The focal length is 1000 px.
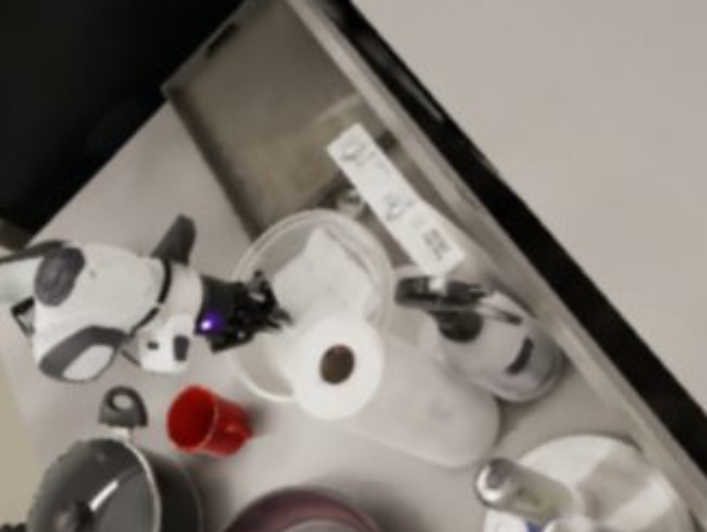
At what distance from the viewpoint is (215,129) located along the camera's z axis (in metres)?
1.607

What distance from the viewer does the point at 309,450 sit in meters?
1.318

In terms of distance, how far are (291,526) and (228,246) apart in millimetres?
445

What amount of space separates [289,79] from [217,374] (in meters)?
0.472

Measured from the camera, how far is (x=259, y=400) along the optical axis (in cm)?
138.8

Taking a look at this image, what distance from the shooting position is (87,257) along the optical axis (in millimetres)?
1063

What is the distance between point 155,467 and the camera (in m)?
1.322

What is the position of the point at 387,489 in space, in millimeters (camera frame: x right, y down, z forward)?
(41, 277, 1239)

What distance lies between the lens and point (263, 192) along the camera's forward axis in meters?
1.507

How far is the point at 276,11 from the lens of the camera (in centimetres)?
162.1

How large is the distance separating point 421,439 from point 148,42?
93.1cm

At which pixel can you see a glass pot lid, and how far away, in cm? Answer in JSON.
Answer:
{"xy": [79, 511], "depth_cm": 130.8}

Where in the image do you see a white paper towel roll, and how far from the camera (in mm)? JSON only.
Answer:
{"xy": [380, 378], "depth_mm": 965}

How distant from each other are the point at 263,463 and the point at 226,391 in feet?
0.425

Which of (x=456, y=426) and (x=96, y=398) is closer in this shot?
(x=456, y=426)

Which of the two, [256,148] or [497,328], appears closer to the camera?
[497,328]

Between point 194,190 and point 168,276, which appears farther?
point 194,190

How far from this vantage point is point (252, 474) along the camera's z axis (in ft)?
4.439

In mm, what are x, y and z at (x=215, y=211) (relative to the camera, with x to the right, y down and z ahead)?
(-216, -85, 1553)
